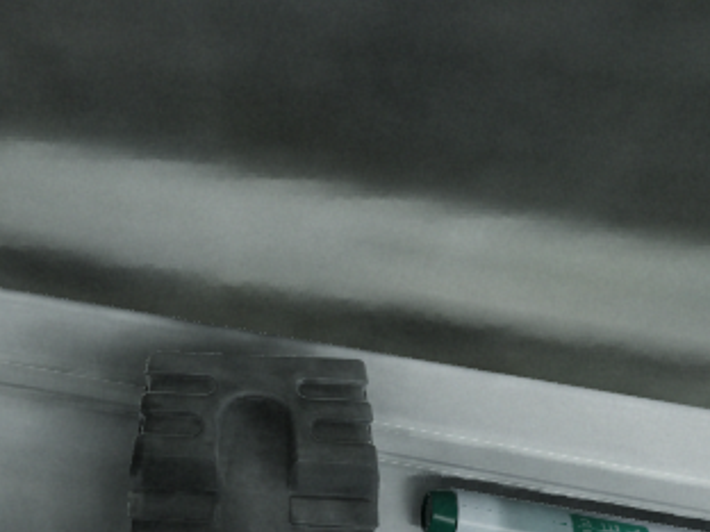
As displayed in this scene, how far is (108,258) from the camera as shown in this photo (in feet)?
2.185

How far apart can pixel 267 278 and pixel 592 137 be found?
12.97 inches

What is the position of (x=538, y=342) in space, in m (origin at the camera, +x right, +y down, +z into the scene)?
(0.187, 0.087, 0.743)

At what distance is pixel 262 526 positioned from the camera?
0.127m

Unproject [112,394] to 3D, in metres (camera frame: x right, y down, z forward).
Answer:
(-0.079, 0.041, 0.191)

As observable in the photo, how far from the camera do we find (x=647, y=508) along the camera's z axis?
0.220 meters

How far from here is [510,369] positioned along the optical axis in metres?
0.800

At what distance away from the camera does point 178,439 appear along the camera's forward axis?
131 millimetres

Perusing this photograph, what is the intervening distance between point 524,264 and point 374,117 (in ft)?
0.734

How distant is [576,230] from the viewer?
58.6 centimetres

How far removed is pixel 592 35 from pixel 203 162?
0.293m

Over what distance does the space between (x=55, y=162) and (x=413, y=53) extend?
32.4cm

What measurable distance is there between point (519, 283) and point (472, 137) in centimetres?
19.8

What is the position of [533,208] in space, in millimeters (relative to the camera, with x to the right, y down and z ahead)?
(136, -44, 565)

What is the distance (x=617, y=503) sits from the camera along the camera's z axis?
0.219 metres

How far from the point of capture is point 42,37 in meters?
0.440

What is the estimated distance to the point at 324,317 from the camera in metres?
0.734
